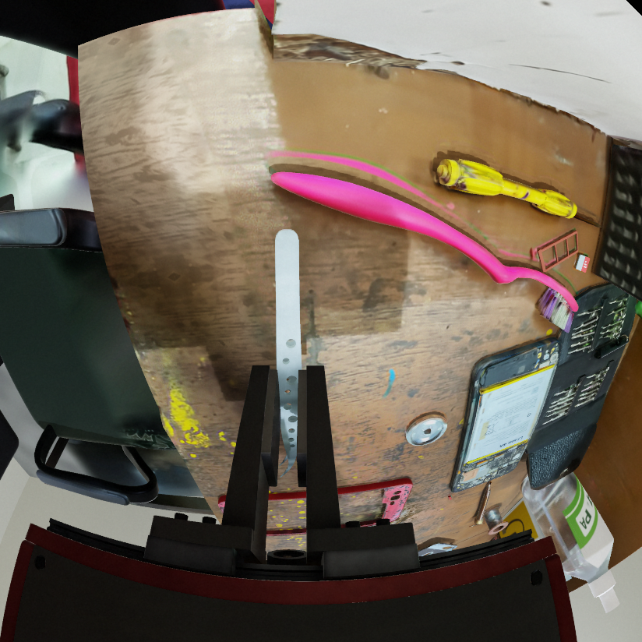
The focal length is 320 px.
**Question:** The point at column 638, row 234 is how far from the camera? No need to be exact. Tell me briefly.
**Answer:** Estimated at 4 inches.

**Question:** Identify whichever of the yellow screwdriver at column 469, row 172 and the opened black phone at column 510, row 380 lies farther from the camera. Tell me briefly.
**Answer:** That's the opened black phone.

**Question:** Please report the distance between the lens and the silver metal tweezers at column 289, row 250. No need to be exact. Tell me briefly.
**Answer:** The depth is 4 inches.

**Question:** Depth estimate for the point at column 287, row 409, please. No need to be exact. Tell me briefly.
**Answer:** 5 inches, roughly.

**Question:** From the camera, how far is the point at column 114, row 547? No need to be exact. Tell me briefly.
**Answer:** That's 2 inches.

